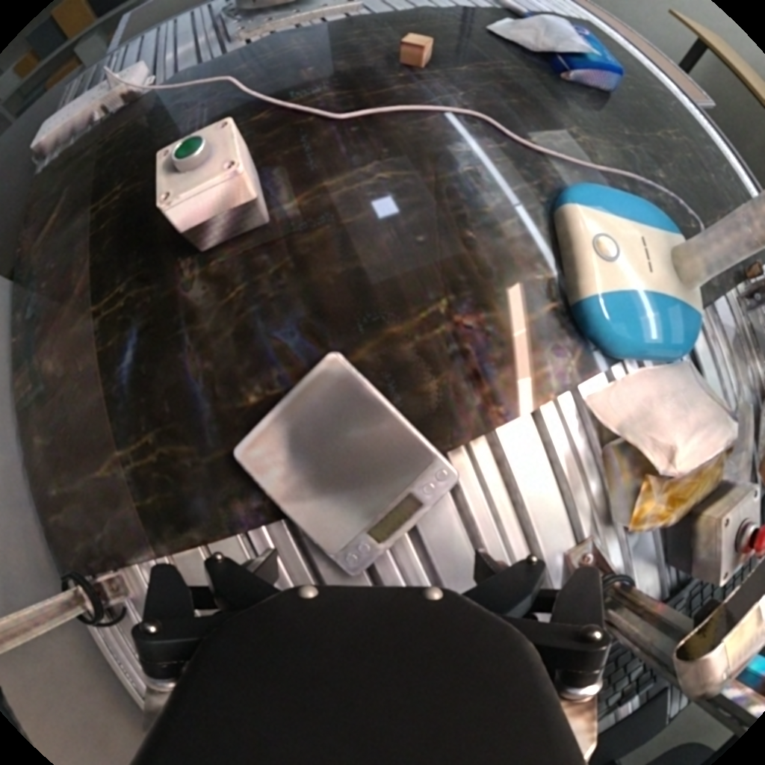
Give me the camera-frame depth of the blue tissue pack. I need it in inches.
10.3 inches
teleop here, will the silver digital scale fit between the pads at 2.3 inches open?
no
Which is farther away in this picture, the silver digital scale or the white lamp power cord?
the white lamp power cord
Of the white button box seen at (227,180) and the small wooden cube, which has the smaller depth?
the white button box
